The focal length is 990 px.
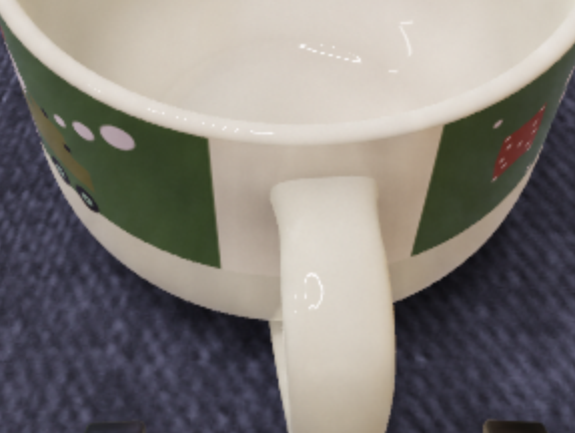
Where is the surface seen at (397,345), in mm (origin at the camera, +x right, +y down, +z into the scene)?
(25, 29, 230)

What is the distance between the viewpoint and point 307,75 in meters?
0.265

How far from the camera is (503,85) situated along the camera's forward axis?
157mm

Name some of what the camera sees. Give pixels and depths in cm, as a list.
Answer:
- mug (419, 15): 25.8 cm

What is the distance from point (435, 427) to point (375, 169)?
0.082 metres

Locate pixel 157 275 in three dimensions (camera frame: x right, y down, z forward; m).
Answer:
(-0.026, 0.012, 0.202)

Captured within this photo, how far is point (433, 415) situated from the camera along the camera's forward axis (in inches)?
8.68

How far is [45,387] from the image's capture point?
22.3cm

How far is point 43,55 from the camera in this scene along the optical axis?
0.525ft

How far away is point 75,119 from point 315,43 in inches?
4.51

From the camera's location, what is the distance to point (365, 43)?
0.872 feet

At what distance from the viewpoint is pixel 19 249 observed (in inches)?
9.54

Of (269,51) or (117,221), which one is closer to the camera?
(117,221)

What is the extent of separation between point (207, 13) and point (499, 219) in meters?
0.103

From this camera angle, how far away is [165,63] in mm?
259

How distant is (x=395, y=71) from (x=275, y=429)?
0.329 ft

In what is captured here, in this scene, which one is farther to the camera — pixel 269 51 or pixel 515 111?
pixel 269 51
